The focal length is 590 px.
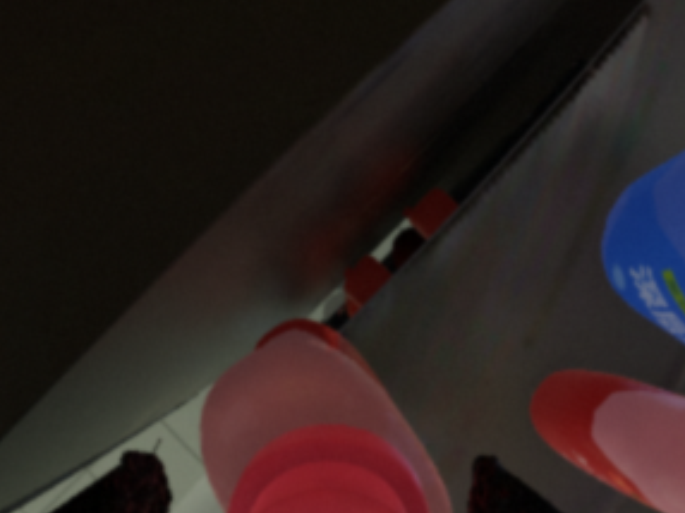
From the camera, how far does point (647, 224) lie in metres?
0.224

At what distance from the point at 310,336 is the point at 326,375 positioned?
0.078m

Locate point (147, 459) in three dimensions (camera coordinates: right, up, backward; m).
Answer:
(-0.031, -0.033, -0.086)

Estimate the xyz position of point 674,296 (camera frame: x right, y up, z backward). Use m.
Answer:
(0.137, -0.017, -0.216)

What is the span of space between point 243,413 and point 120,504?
0.040 m

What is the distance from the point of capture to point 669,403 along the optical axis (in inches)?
6.94

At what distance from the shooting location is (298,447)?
0.095m

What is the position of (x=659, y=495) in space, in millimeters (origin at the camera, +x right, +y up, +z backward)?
(100, -75, -156)

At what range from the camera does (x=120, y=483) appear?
0.243 ft

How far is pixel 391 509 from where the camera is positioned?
0.079 meters

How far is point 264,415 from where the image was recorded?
0.360 feet

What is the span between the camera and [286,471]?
0.094 m

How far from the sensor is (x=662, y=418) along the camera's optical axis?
0.560 ft

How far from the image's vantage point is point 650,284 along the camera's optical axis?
0.231 meters
